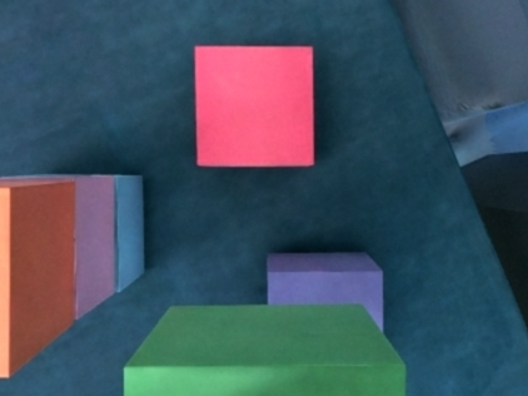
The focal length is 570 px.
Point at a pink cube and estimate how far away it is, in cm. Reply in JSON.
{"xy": [245, 102], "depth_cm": 34.1}
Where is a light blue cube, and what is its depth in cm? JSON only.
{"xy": [133, 192], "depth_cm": 38.4}
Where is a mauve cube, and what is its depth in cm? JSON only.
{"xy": [96, 286], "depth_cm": 31.1}
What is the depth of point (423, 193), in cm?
41.3
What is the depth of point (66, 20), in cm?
40.9
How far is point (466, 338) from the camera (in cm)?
41.6
